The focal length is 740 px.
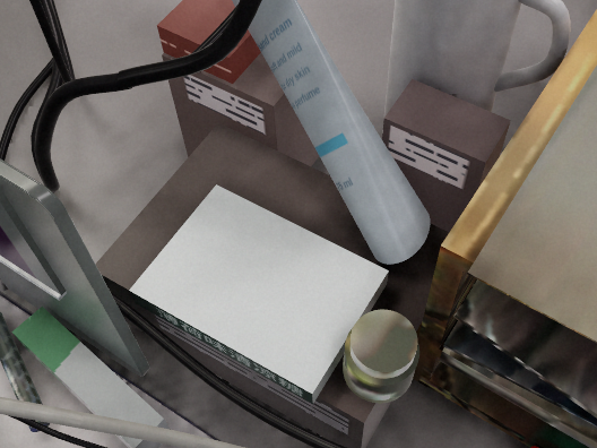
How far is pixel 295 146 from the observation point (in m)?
0.427

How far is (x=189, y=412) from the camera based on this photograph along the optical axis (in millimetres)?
383

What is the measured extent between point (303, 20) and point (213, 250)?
0.114 m

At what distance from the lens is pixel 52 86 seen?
0.499 metres

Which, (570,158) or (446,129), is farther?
(446,129)

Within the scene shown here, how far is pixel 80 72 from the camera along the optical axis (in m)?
0.515

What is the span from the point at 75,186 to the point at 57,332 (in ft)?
0.366

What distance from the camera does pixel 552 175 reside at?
29.0cm

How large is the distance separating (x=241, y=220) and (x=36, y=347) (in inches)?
4.82

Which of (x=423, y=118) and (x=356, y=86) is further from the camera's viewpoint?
(x=356, y=86)

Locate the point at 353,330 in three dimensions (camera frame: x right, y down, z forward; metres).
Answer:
(0.023, 0.044, 0.309)

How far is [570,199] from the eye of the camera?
28.3cm

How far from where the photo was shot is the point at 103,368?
373mm

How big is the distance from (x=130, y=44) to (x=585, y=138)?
340 mm

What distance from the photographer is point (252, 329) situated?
1.090 feet

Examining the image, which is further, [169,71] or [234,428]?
[234,428]

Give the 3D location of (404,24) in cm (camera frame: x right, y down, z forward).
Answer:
(5.0, -9.5, 35.3)
